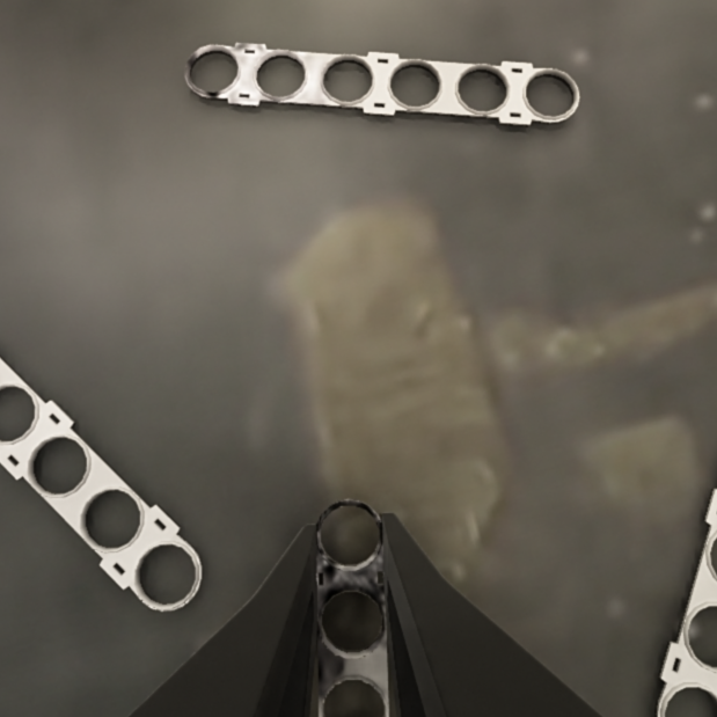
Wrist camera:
i need the depth for the strip at (364, 582)
I need it in centimetres.

10.3

i need the depth for pixel (622, 227)
I need it in centimetres.

12.2

i need the depth for pixel (220, 220)
I need it in centimetres.

12.2

i need the depth for pixel (133, 177)
I need it in centimetres.

12.4

